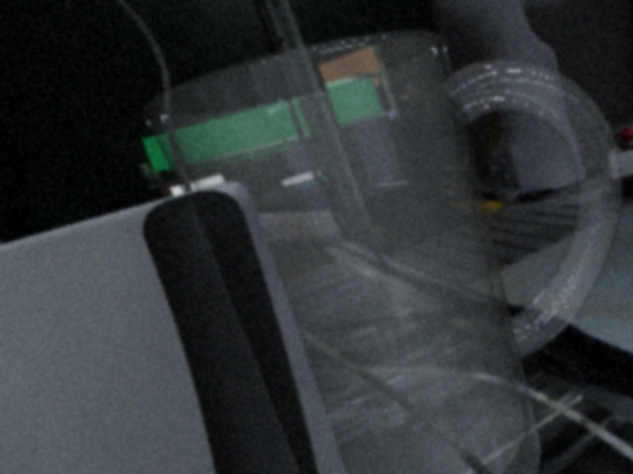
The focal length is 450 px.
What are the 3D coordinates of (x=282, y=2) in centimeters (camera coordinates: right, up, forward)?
(-1.9, 28.0, 61.3)

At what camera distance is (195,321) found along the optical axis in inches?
0.76

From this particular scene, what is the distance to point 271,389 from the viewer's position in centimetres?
5.2

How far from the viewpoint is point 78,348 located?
0.244 ft

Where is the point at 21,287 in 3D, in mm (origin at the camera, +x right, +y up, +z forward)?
(-35, -7, 75)

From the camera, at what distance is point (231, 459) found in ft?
0.058

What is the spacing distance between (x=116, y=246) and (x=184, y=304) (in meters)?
0.046

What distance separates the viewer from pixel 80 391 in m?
0.077

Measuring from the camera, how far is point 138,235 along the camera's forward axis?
0.185 feet

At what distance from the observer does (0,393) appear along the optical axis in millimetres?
82

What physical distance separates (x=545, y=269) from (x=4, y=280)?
18.70 inches

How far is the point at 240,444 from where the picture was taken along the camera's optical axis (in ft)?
0.063

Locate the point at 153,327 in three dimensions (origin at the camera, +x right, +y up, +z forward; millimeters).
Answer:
(-17, -11, 63)

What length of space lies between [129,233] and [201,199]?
0.014 meters

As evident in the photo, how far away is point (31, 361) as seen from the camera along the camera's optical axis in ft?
0.259
